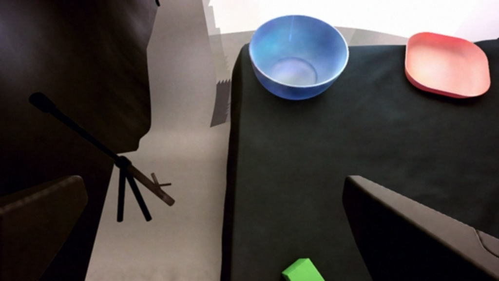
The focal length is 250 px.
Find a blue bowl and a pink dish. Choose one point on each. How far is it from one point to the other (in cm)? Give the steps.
Blue bowl: pixel (297, 59), depth ≈ 44.5 cm
Pink dish: pixel (448, 77), depth ≈ 43.1 cm
Gap across the image ≈ 26.2 cm
Depth gap = 44.5 − 43.1 = 1.4 cm
Distance = √(gap across the image² + depth gap²) = √(26.2² + 1.4²) = 26.2 cm
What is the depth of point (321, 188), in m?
0.350
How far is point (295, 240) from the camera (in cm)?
32.1
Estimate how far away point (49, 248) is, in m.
0.069
